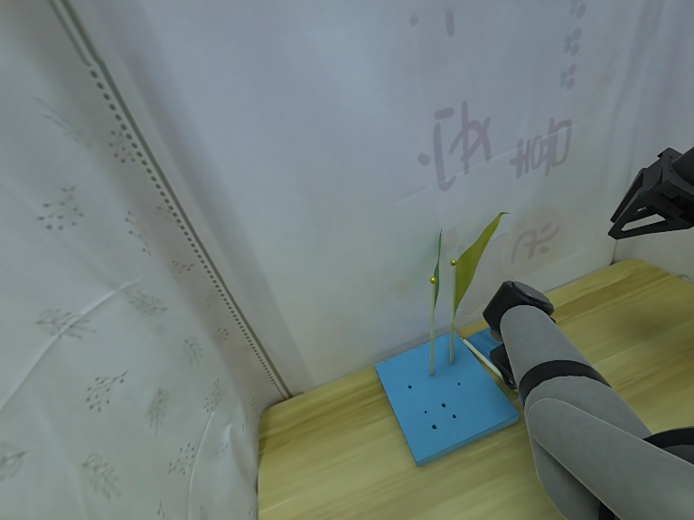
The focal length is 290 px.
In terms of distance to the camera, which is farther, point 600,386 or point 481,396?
point 481,396

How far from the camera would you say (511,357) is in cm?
28.5

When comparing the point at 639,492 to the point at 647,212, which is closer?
the point at 639,492

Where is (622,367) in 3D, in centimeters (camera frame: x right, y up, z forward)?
(51.4, -20.2, 54.5)

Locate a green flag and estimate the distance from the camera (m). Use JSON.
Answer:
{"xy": [433, 285], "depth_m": 0.423}

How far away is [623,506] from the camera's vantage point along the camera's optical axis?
0.114 m

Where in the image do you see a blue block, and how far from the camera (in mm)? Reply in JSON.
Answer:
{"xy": [458, 392], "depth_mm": 552}

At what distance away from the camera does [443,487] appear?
1.541 ft

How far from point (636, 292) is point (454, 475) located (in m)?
0.583

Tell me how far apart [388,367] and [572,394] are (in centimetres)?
45.6

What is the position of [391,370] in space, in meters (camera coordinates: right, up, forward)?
(0.095, -0.235, 0.618)

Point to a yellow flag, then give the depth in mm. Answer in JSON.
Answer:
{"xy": [464, 268], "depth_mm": 480}

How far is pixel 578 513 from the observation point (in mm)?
160

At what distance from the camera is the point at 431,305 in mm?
452

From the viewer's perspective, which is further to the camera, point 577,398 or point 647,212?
point 647,212

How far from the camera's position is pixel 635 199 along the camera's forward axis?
1.189ft

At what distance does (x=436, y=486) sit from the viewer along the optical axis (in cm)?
47.4

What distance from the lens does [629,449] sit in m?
0.124

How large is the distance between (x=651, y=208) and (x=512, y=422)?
39.1 centimetres

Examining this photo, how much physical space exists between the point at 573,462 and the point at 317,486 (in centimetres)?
49.8
